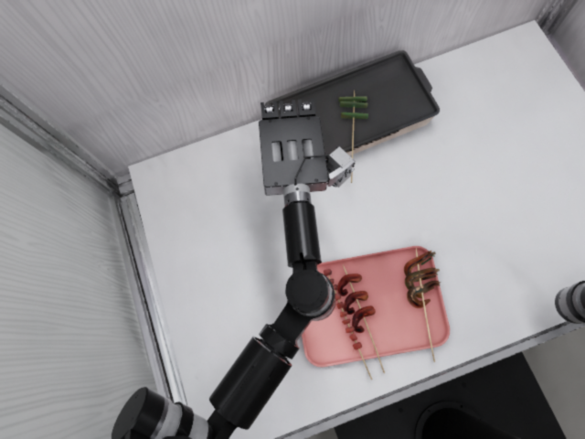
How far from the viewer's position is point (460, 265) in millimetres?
925

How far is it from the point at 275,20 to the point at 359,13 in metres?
0.184

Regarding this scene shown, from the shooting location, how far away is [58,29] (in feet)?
2.124

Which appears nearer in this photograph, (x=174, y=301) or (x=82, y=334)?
(x=82, y=334)

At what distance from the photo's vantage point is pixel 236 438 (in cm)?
85.6

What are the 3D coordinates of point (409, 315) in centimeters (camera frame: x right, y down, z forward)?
(24.6, 20.2, 89.9)

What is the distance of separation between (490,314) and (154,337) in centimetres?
74.7

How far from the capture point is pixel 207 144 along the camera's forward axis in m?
1.045

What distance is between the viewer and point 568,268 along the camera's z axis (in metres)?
0.909

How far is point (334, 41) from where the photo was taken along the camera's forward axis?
3.001 feet

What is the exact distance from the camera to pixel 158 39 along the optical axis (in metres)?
0.738

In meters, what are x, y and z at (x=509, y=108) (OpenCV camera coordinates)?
(0.521, -0.267, 1.022)

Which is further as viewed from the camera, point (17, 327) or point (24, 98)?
point (24, 98)

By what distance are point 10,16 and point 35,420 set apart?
548 millimetres

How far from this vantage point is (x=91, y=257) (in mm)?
858

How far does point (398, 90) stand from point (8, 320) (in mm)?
868
